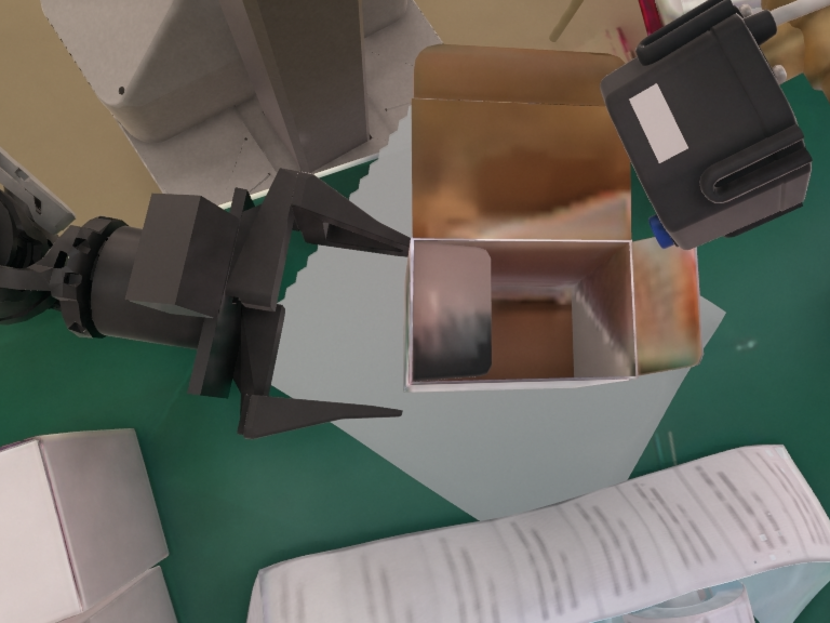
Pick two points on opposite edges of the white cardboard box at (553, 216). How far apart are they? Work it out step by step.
Actual size ≈ 20.0 cm
Opposite edges: (553, 50), (553, 388)
Size in the image = 388 − 50 = 338 px
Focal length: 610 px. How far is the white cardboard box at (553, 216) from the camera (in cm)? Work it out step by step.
Distance from the camera = focal length × actual size / size in the image = 610 × 20.0 / 338 = 36.1 cm
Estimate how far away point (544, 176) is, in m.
0.303
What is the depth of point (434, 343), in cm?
28.7
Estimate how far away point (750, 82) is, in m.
0.162
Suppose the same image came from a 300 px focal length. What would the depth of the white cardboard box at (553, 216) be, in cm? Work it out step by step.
Distance from the camera = focal length × actual size / size in the image = 300 × 20.0 / 338 = 17.8 cm
